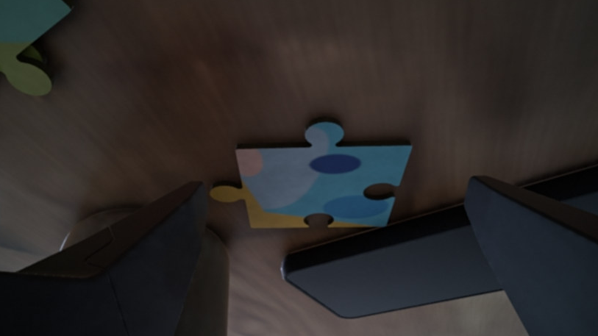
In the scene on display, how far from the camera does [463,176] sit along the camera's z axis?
0.477 ft

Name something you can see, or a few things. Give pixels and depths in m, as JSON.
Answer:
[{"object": "black smartphone", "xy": [408, 265], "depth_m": 0.177}]

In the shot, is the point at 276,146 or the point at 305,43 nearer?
the point at 305,43

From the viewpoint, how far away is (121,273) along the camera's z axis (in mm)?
66

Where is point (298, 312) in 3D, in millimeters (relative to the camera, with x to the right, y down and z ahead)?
(-1, 98, 254)

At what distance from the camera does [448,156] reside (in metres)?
0.136

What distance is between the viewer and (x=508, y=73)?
110 millimetres

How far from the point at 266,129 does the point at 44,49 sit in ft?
0.212

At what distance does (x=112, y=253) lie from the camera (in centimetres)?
6.7

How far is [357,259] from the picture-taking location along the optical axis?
170 mm

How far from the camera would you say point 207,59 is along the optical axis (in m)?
0.102

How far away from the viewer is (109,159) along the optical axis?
0.430 feet

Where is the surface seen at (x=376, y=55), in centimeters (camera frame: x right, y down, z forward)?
(2.1, -3.0, 10.4)

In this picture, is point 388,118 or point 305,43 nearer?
point 305,43

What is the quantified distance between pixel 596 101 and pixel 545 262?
66mm

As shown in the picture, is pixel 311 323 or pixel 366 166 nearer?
pixel 366 166

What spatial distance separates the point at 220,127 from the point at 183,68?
23 mm

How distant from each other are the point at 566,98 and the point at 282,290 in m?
0.167
